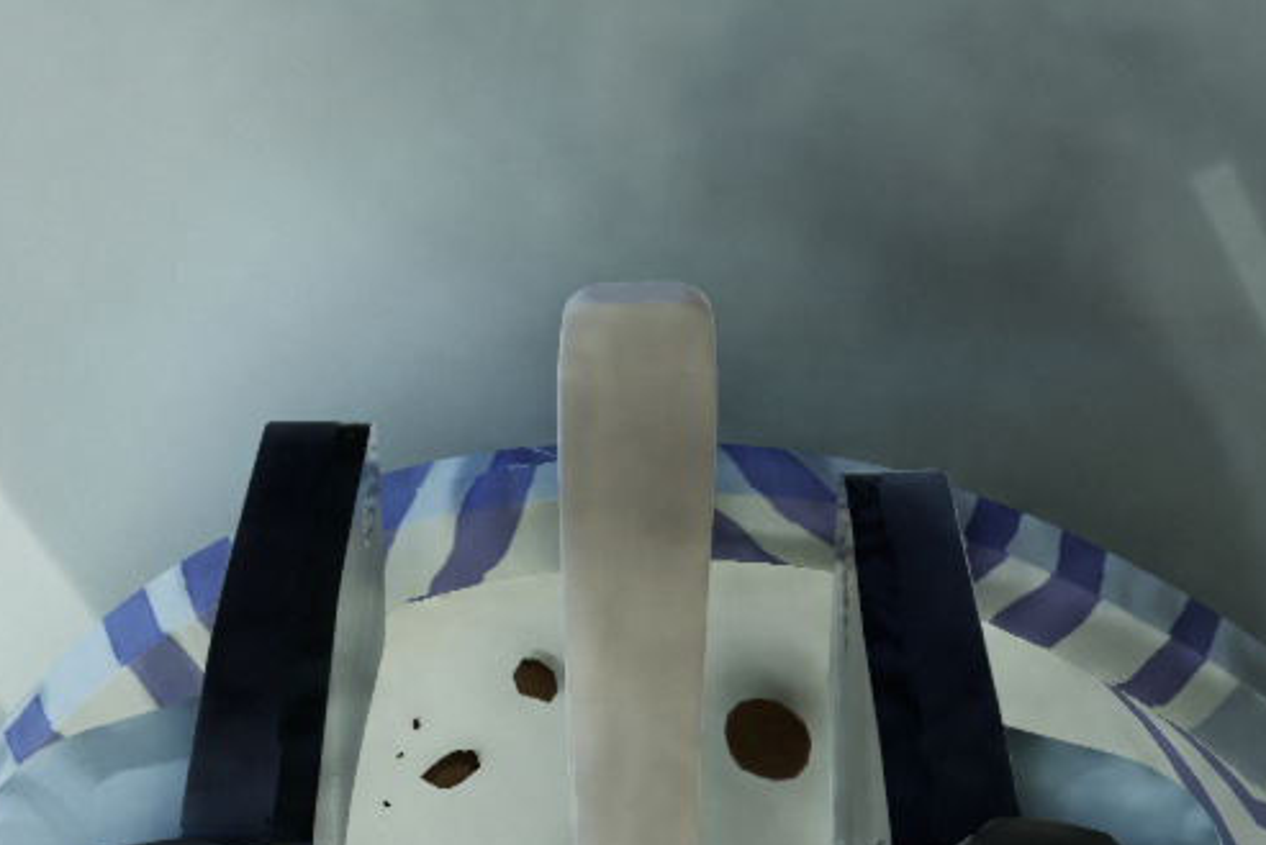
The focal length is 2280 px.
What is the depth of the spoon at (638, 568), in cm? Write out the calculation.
Real span ≈ 1.1 cm
Opposite edges: (562, 568), (710, 568)
Span in the image = 710 - 562 = 148 px
Depth = focal length * real span / span in the image = 2280 * 1.1 / 148 = 16.9 cm
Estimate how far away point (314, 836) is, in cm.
12.4
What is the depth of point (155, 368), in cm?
21.5
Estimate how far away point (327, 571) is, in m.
0.140
